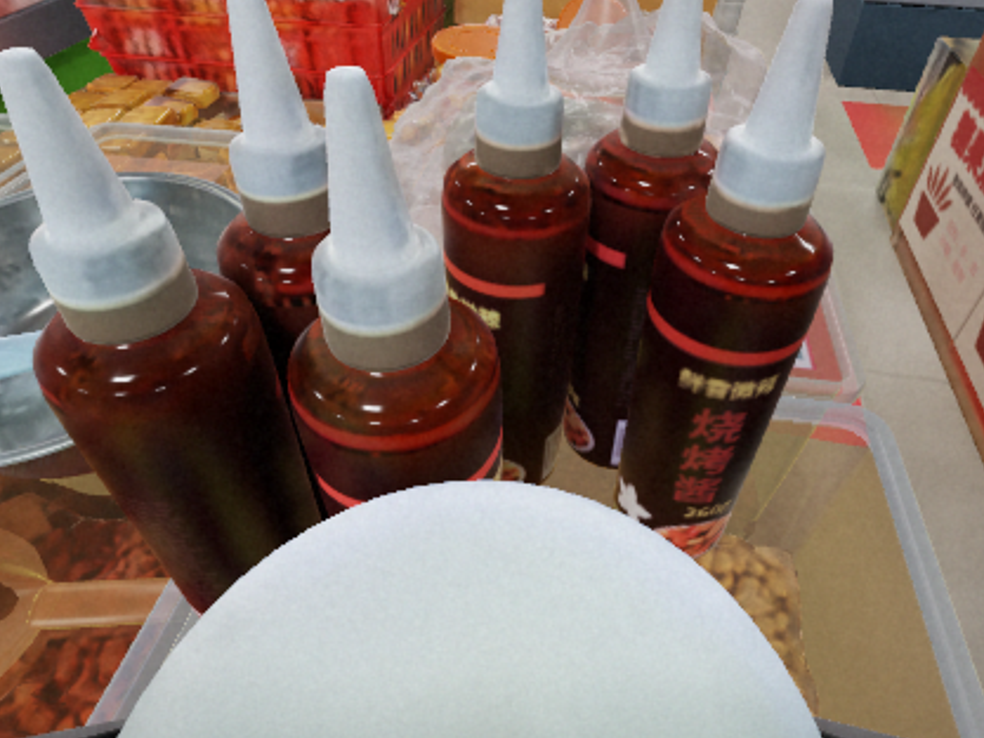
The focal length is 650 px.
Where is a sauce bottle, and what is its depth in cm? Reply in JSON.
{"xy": [702, 286], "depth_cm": 18.1}
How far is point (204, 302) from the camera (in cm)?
15.8
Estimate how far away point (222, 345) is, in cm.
15.3
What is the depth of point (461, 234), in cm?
20.7
